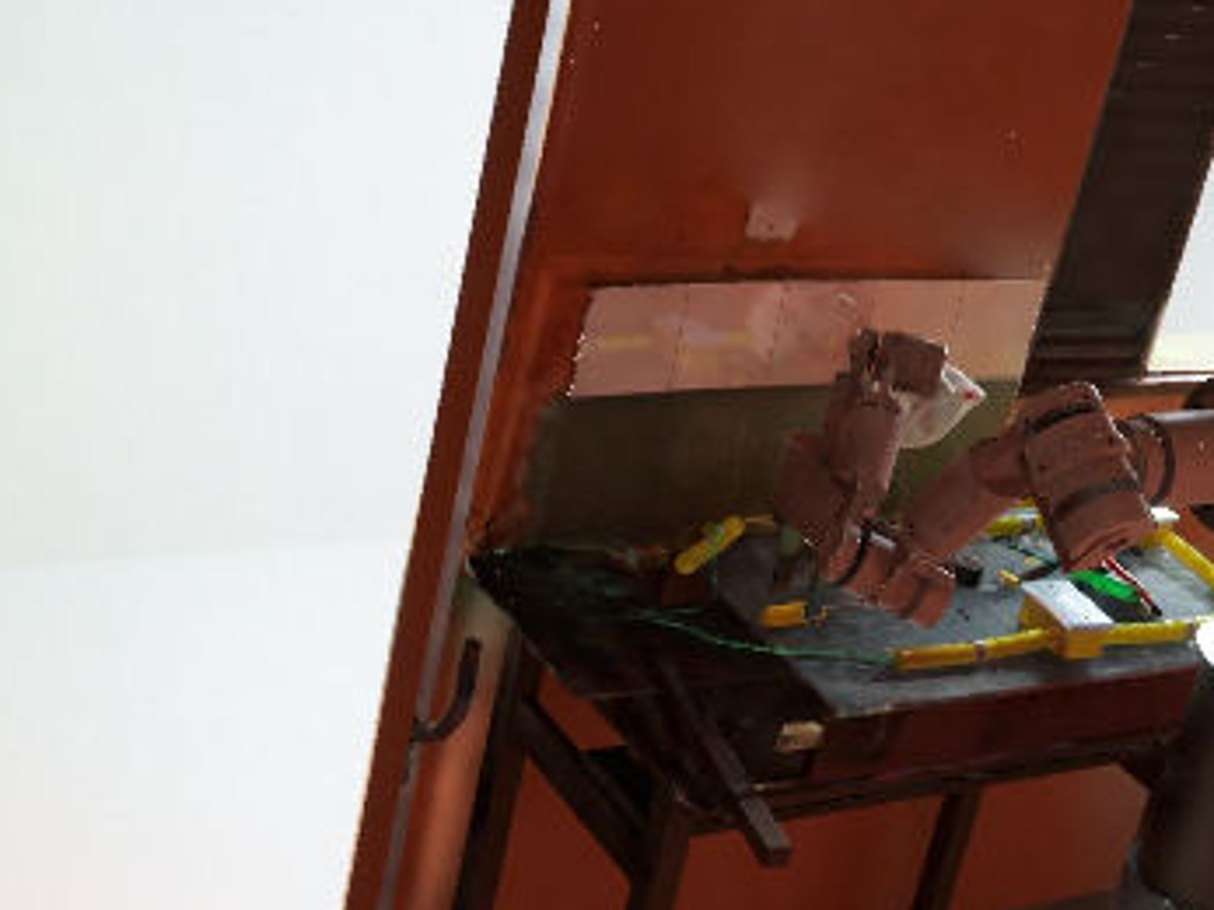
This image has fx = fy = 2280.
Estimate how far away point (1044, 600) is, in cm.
284.1
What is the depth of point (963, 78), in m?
3.04
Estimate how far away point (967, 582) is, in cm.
294.0
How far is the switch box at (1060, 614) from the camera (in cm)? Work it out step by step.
Physical size ~ 12.5 cm
Opposite edges: (1027, 581), (1098, 652)
Size in pixels = sqrt((1098 - 1027)**2 + (652 - 581)**2) = 100 px
Distance from the camera = focal length * physical size / size in pixels = 2280 * 12.5 / 100 = 285.0 cm
